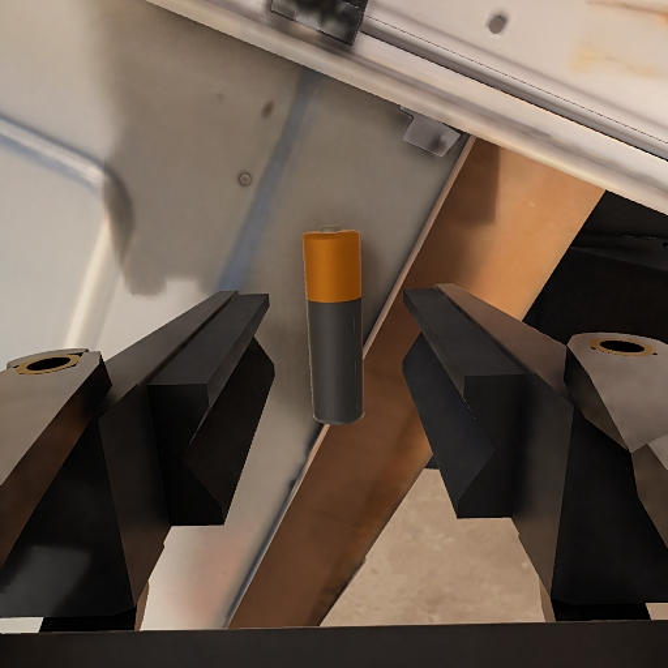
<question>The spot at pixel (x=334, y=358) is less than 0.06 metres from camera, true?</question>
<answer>no</answer>
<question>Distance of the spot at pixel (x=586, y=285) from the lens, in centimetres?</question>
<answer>approximately 52.0 centimetres</answer>
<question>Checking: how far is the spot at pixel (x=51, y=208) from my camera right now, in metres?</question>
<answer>approximately 0.118 metres</answer>
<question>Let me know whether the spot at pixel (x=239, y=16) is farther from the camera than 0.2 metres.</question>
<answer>no</answer>
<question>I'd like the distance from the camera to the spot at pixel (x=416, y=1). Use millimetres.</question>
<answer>approximately 96 millimetres</answer>
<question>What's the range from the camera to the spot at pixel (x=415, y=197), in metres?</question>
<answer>approximately 0.114 metres</answer>
